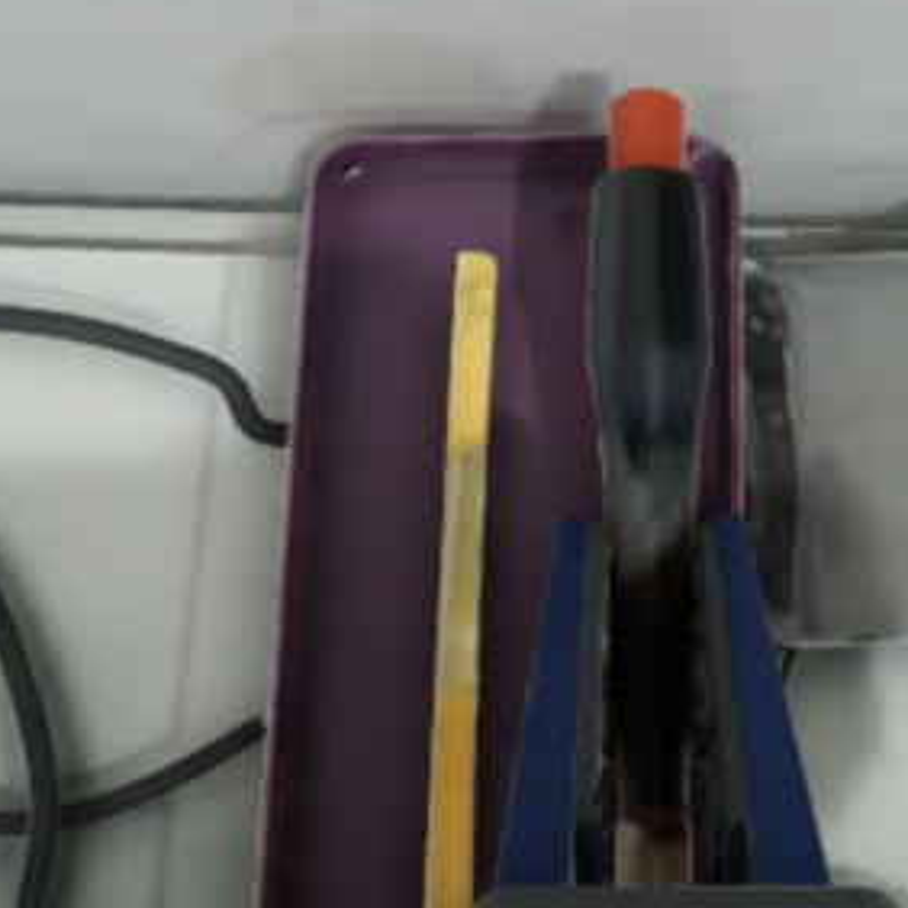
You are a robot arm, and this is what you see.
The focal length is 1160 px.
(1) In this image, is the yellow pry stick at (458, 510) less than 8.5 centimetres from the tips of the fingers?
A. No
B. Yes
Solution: B
